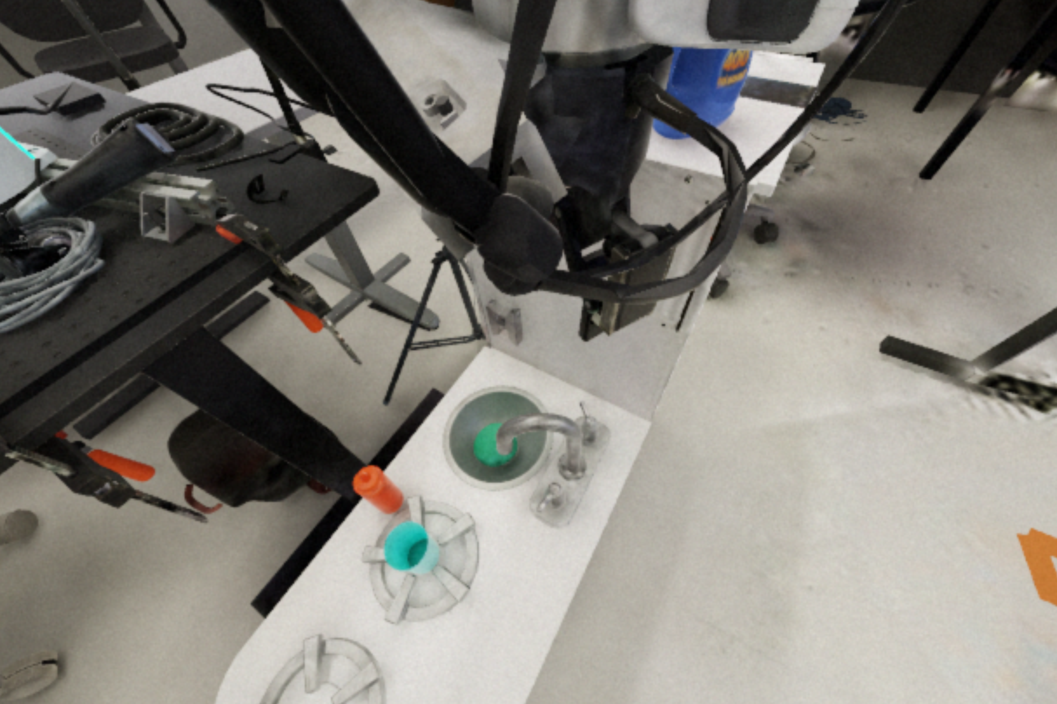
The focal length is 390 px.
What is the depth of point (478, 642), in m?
0.437
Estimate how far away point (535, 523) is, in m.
0.507
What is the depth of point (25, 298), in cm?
38.9
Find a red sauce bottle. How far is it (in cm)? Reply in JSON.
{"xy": [371, 487], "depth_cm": 45.1}
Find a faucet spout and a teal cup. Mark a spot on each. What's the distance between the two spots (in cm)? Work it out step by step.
Faucet spout: at (512, 429), depth ≈ 41.9 cm
Teal cup: at (403, 551), depth ≈ 46.6 cm
Gap in the image plane ≈ 20.4 cm
Depth gap = 46.6 − 41.9 = 4.7 cm
Total distance = √(gap in the image plane² + depth gap²) = √(20.4² + 4.7²) = 20.9 cm
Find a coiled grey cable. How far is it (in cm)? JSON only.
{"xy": [74, 264], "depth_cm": 40.9}
